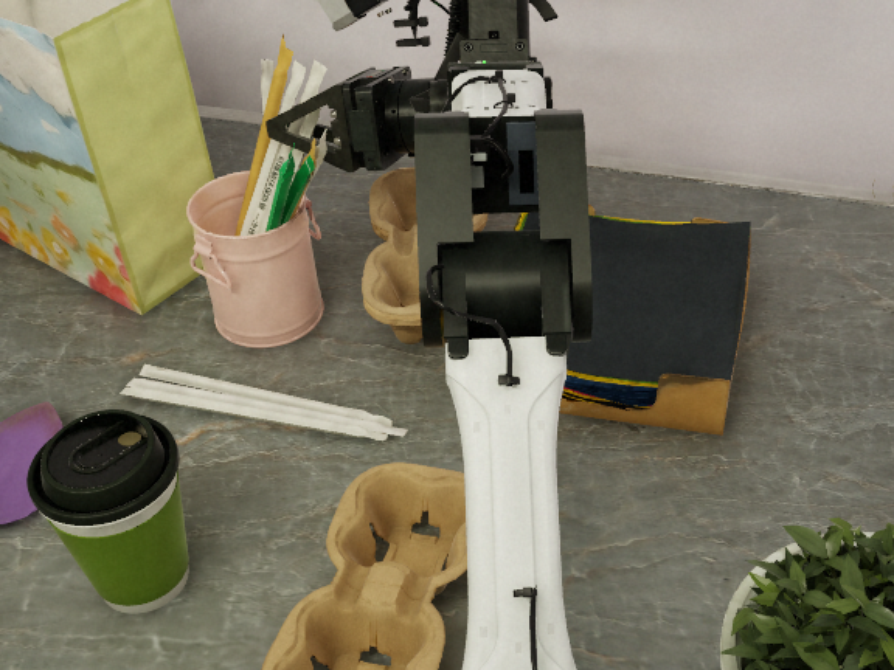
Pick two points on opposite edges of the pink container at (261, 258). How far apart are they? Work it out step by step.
Real size: about 9.8 cm
Edge pixels: (191, 265), (313, 254)
Size in pixels = sqrt((313 - 191)^2 + (265 - 254)^2) = 122 px
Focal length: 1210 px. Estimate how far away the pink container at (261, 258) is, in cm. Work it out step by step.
Depth = focal length * real size / size in pixels = 1210 * 9.8 / 122 = 97.2 cm
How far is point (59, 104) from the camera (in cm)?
92.0
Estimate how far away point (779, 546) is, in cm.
87.6
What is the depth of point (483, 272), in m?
0.633
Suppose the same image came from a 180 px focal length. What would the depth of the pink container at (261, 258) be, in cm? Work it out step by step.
Depth = focal length * real size / size in pixels = 180 * 9.8 / 122 = 14.5 cm
